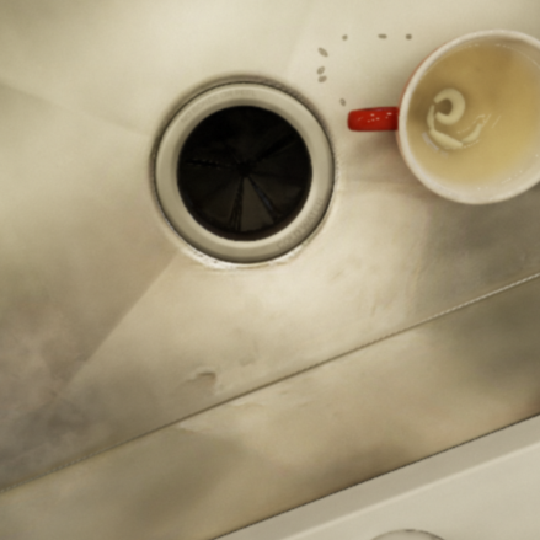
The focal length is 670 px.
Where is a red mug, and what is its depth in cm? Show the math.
Position in the image: (523, 99)
Opposite edges: (426, 56), (525, 190)
Size in the image = sqrt((525 - 426)^2 + (190 - 56)^2) = 167 px
Physical size: about 9.2 cm
Distance = focal length * physical size / size in the image = 670 * 9.2 / 167 = 36.9 cm
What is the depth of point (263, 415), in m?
0.419
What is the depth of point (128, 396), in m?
0.463
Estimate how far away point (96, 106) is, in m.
0.422
